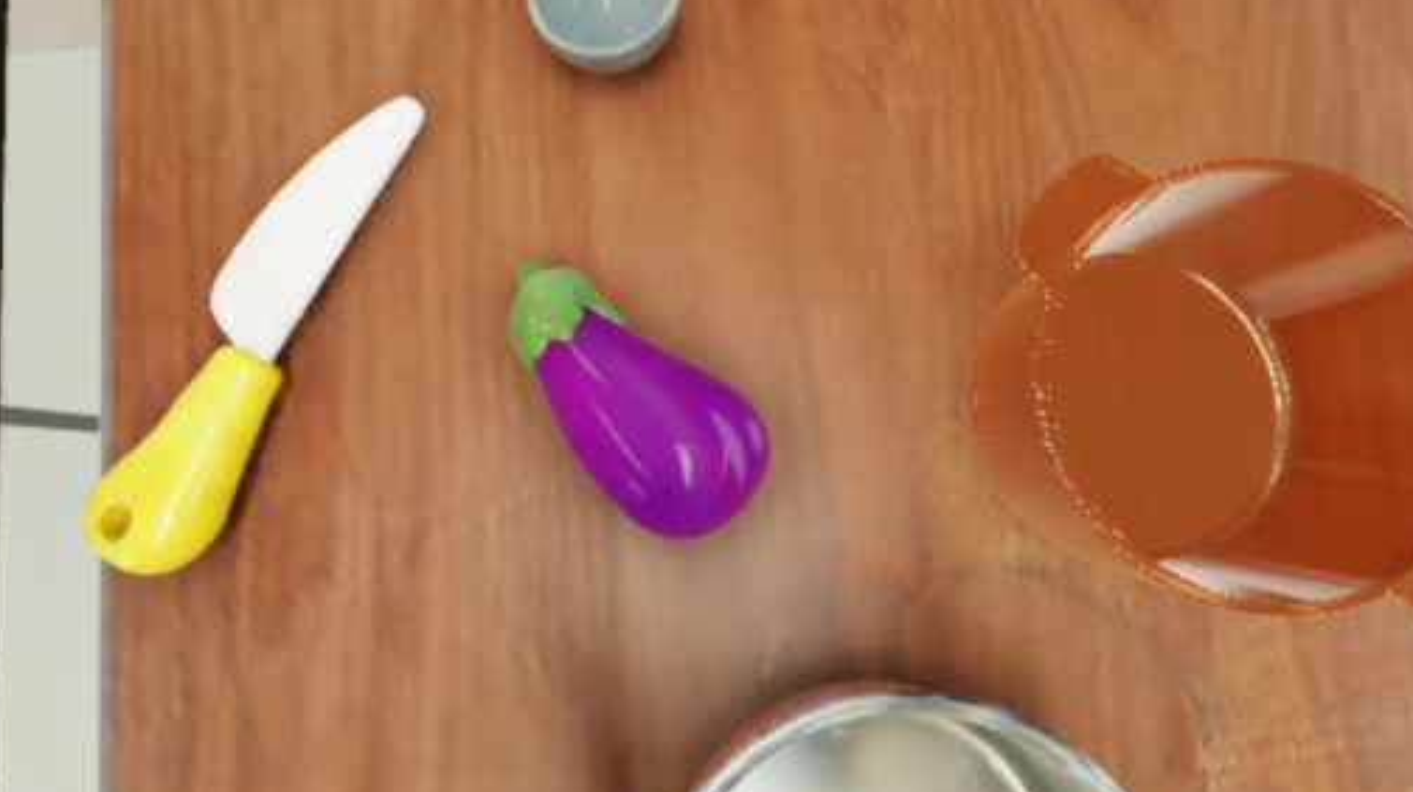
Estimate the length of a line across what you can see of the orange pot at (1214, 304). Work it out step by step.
Real size ≈ 8.6 cm
Edge pixels: (1250, 614), (1257, 157)
Size in pixels = √((1257 − 1250)² + (614 − 157)²) = 457 px
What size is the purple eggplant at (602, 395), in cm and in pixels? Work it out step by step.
Real size ≈ 7.0 cm
Edge pixels: (508, 325), (749, 504)
Size in pixels = √((749 − 508)² + (504 − 325)²) = 300 px
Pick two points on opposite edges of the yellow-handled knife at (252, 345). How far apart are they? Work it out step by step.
Real size ≈ 12.8 cm
Edge pixels: (121, 569), (399, 98)
Size in pixels = √((399 − 121)² + (569 − 98)²) = 547 px
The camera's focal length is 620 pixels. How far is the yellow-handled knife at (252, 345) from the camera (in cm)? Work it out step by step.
Distance from the camera = focal length × real size ÷ size in pixels = 620 × 12.8 ÷ 547 = 14.5 cm
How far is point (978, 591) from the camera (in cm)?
15.0
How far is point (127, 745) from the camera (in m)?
0.150
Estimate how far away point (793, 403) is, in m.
0.155
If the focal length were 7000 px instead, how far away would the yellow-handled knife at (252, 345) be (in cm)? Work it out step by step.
Distance from the camera = focal length × real size ÷ size in pixels = 7000 × 12.8 ÷ 547 = 163.8 cm
